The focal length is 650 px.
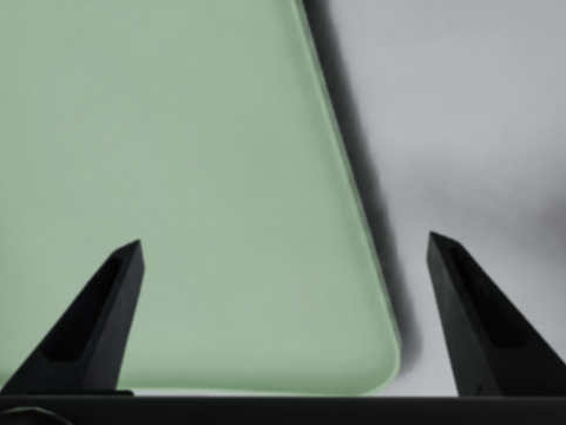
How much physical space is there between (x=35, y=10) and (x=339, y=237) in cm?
16.5

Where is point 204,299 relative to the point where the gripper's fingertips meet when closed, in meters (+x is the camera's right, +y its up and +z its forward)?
(-0.042, -0.035, 0.157)

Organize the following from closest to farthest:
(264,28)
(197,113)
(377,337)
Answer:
(264,28) < (197,113) < (377,337)

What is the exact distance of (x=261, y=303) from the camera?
1.089 feet

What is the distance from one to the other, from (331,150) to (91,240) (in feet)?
0.49

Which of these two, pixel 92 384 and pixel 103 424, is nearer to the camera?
pixel 103 424

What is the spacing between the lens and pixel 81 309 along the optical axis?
0.16 meters

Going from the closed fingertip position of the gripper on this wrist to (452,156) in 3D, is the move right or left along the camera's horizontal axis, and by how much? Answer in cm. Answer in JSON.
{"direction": "right", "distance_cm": 6.7}

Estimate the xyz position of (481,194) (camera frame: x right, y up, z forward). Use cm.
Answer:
(8.1, 0.7, 26.5)

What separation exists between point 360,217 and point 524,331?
0.436ft

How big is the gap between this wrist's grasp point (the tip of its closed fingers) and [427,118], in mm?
101

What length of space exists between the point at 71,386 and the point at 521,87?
187 mm

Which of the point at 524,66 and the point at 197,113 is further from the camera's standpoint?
the point at 197,113

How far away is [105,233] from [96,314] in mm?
183

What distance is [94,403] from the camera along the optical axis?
0.338ft

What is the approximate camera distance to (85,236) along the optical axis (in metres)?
0.35

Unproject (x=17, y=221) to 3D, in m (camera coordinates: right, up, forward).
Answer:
(-0.147, -0.005, 0.359)

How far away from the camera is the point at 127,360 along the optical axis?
0.39 m

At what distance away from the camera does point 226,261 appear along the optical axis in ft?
1.06

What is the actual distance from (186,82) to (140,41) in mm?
25

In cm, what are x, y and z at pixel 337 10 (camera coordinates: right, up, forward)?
(2.1, 7.6, 24.4)

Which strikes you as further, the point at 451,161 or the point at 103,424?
the point at 451,161

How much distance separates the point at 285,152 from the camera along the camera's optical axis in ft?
0.92

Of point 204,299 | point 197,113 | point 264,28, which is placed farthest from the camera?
point 204,299

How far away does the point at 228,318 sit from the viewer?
1.133ft

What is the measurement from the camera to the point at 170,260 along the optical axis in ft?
1.10

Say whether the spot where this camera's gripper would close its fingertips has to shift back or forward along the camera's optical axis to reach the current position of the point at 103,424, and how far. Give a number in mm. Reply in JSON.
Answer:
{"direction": "back", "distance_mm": 87}
